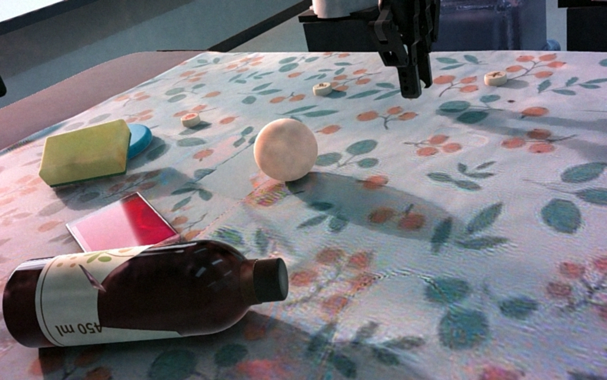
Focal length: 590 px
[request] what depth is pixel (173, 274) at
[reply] 38.2 cm
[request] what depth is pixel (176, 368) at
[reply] 38.5 cm
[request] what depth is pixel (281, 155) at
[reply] 55.5 cm
